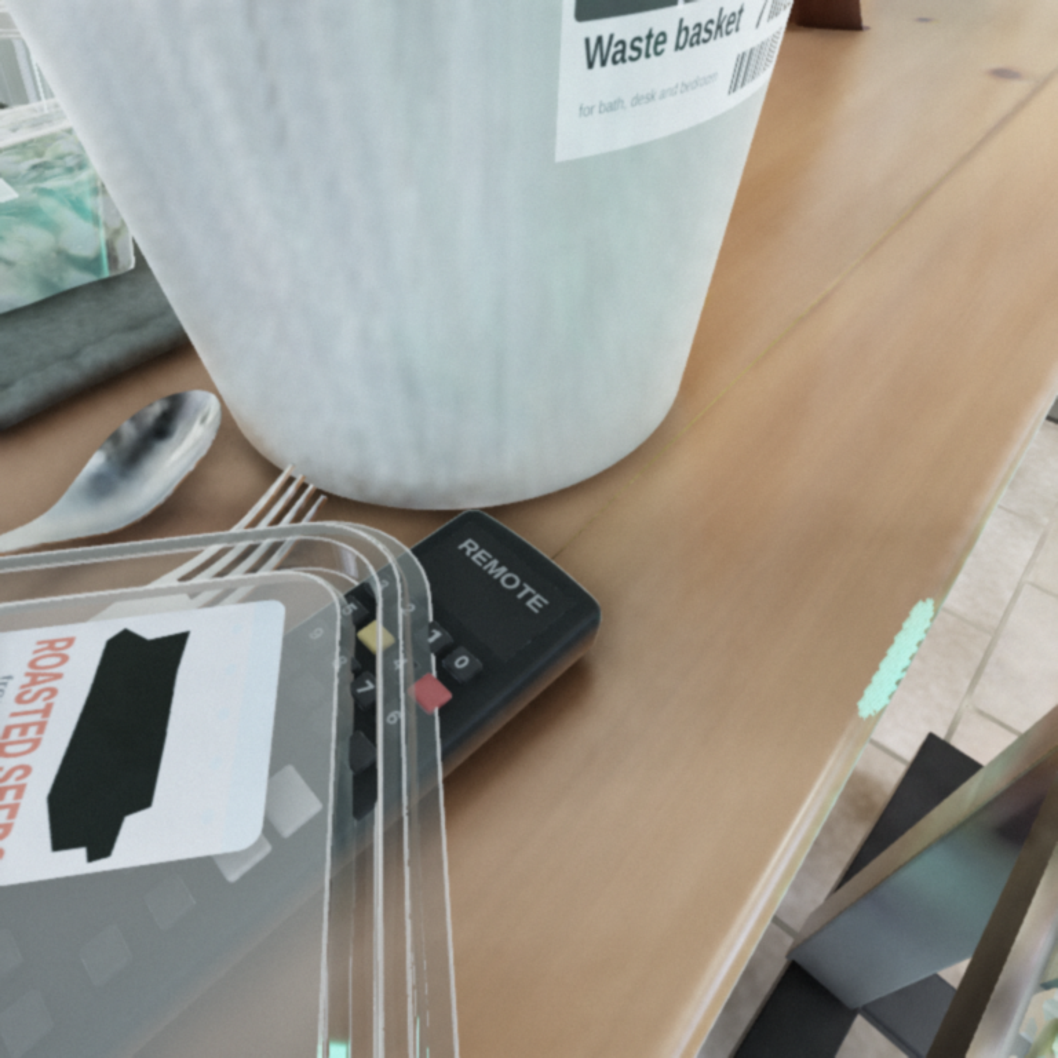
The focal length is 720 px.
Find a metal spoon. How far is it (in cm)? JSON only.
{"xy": [185, 427], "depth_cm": 20.9}
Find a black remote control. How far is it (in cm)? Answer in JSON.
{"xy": [474, 568], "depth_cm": 16.2}
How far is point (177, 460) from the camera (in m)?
0.206
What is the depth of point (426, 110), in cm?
11.6
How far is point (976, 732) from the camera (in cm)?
108.3
